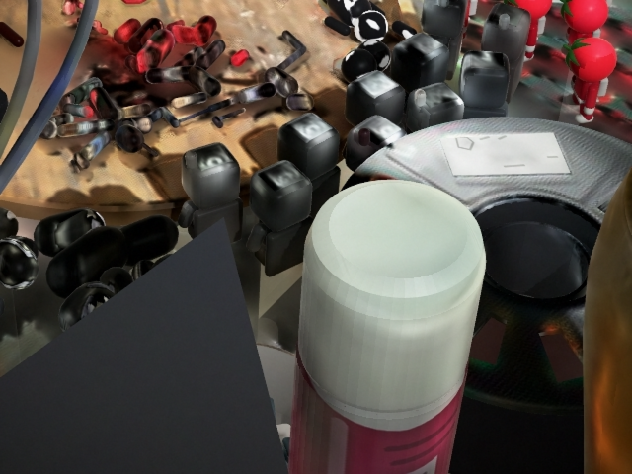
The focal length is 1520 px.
Operator: Is point (291, 231) farther from the camera than point (405, 278), or is it the other way around?
Robot: point (291, 231)
Operator: As seen in the photo, which lies farther from the camera: point (544, 338) or point (165, 353)?
Robot: point (544, 338)
Operator: Camera-to-point (257, 422) range? [centimetres] Round it. Digits only.
Robot: 25
Operator: Work out how far point (602, 311) is from the camera's viewpoint. [centimetres] Round it. Digits only.
Robot: 48
Operator: What is the distance between the camera and point (381, 236)? [centimetres] Round it. Digits only.
Robot: 47
Operator: How much distance lies between point (602, 311) and point (165, 353), point to point? [centimetres] Round it. Digits only.
Robot: 25
